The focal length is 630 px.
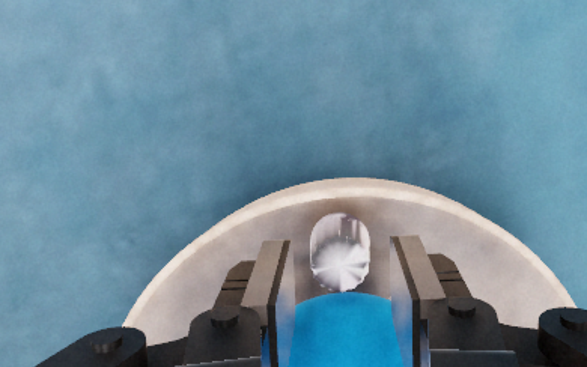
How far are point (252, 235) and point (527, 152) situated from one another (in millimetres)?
87

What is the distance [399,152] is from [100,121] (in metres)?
0.091

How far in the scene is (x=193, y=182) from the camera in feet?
0.649

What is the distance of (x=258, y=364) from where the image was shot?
0.091 m

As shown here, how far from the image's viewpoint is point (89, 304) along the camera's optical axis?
0.693 feet

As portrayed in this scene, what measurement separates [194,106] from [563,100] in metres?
0.112

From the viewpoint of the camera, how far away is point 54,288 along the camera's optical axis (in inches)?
8.28

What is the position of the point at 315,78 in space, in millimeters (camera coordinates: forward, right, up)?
(186, 7, 32)

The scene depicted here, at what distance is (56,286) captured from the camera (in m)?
0.210

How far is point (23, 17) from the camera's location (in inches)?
7.35

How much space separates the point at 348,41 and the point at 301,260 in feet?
0.226

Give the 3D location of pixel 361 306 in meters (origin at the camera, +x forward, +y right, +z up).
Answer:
(0.166, 0.018, -0.031)

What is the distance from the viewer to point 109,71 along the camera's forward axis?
0.190 metres

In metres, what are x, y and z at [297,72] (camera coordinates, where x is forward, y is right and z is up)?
(0.186, 0.001, 0.033)

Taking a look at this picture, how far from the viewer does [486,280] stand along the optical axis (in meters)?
0.181

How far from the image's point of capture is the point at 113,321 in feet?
0.697
